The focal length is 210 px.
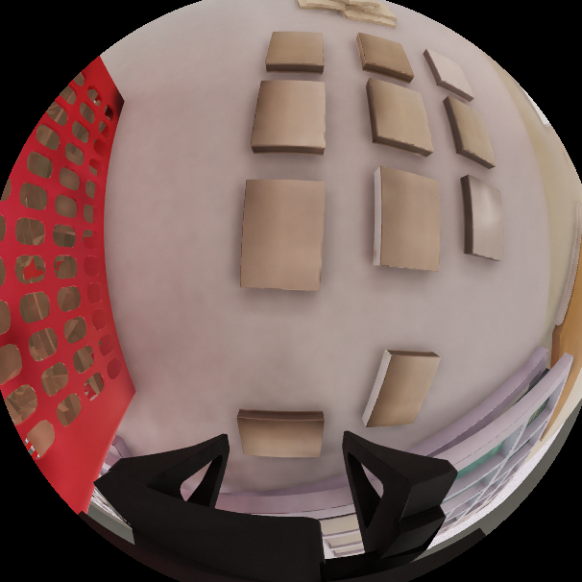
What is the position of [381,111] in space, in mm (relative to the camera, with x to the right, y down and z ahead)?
(51, -103, 83)

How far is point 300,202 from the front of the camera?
9.2 cm

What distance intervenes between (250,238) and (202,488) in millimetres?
133

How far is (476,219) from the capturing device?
0.090 m

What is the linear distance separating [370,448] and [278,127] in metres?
0.159

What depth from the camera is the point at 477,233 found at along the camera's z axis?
3.60 inches

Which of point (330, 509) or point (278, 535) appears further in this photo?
point (330, 509)

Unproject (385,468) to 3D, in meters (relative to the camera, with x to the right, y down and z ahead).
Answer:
(0.033, 0.063, 0.052)

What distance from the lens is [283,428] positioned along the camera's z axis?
109mm

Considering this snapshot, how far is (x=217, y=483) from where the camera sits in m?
0.077

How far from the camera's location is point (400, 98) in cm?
8.1

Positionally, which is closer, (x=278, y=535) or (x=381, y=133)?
(x=278, y=535)

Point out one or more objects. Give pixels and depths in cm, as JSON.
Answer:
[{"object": "beige tile", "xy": [291, 427], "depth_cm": 10.9}, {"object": "red basket", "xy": [92, 272], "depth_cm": 10.1}]

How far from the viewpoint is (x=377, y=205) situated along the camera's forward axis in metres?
0.096

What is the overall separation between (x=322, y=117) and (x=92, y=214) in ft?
0.513

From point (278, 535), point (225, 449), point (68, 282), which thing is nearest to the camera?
point (278, 535)

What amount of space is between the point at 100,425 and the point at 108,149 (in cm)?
18.4

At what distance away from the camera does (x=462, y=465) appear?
7.7 cm
